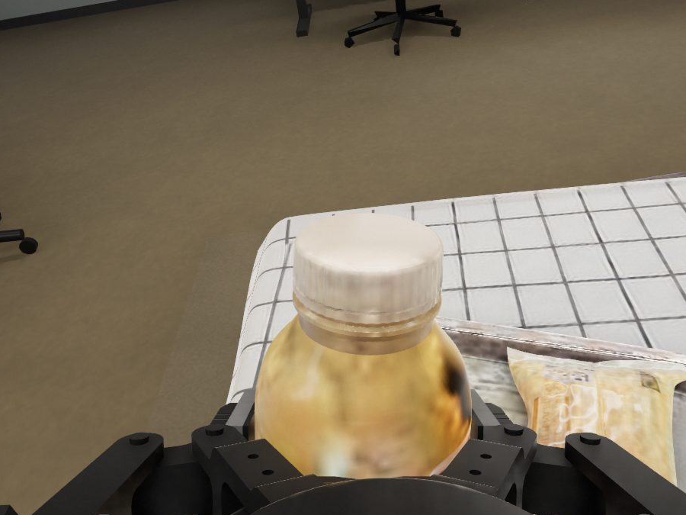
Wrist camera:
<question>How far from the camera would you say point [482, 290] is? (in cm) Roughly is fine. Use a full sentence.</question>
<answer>Relative to the camera, point [482, 290] sits at a depth of 47 cm.</answer>
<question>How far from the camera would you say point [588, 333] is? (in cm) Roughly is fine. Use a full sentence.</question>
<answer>Relative to the camera, point [588, 333] sits at a depth of 42 cm.</answer>
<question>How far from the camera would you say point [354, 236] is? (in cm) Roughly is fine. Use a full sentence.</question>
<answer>Relative to the camera, point [354, 236] sits at a depth of 16 cm.</answer>
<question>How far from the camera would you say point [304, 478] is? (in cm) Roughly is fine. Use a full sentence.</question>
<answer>Relative to the camera, point [304, 478] sits at a depth of 12 cm.</answer>
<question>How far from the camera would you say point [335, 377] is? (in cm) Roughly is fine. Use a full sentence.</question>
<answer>Relative to the camera, point [335, 377] sits at a depth of 15 cm.</answer>
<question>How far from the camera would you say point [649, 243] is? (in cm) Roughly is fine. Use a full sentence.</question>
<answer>Relative to the camera, point [649, 243] sits at a depth of 49 cm.</answer>
